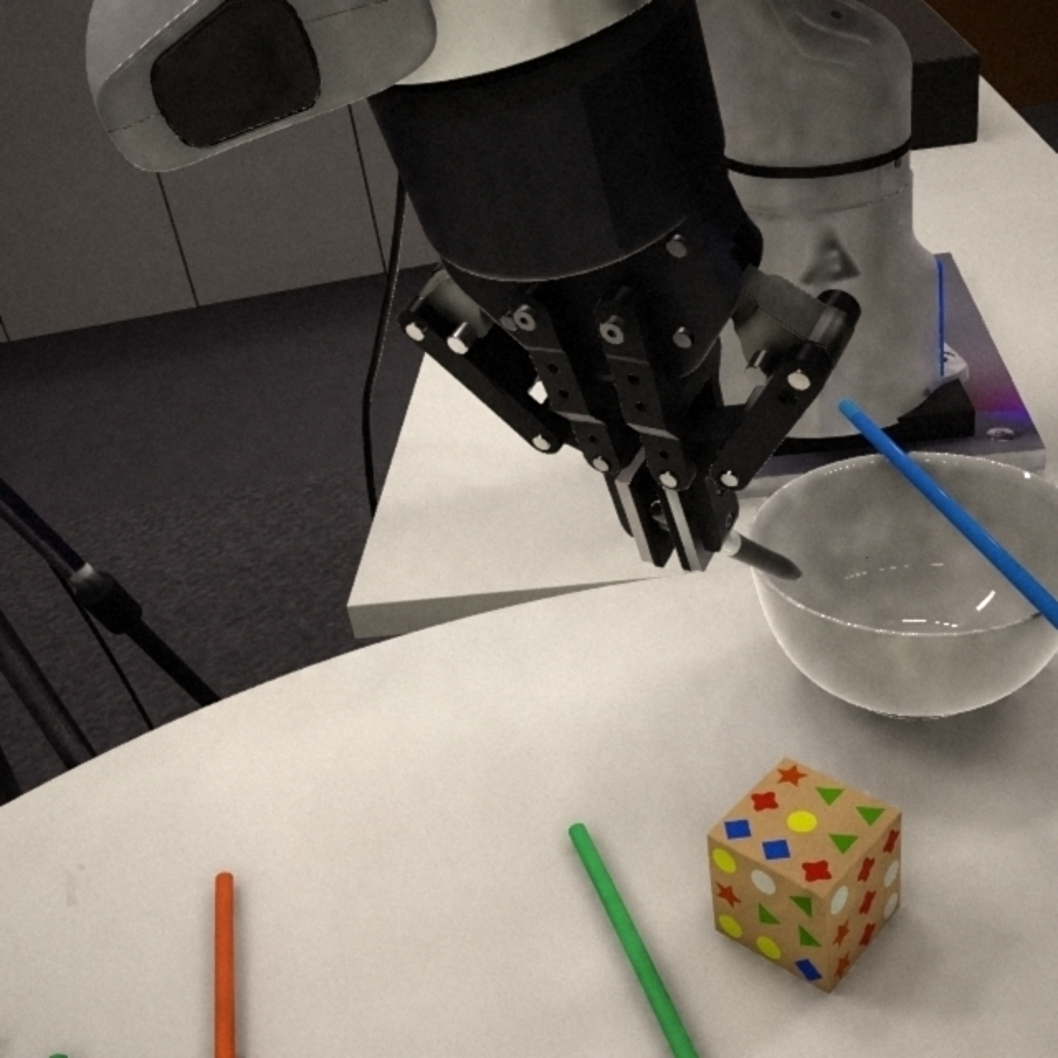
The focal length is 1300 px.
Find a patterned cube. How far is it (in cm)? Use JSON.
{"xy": [782, 890], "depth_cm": 47.9}
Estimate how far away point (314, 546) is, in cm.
227.9
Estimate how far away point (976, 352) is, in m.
0.90
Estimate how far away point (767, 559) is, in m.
0.45
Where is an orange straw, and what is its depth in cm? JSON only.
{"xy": [223, 936], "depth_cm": 55.1}
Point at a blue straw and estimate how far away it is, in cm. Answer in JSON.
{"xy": [1009, 567], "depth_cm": 55.1}
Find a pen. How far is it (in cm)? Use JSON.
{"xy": [746, 548], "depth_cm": 42.8}
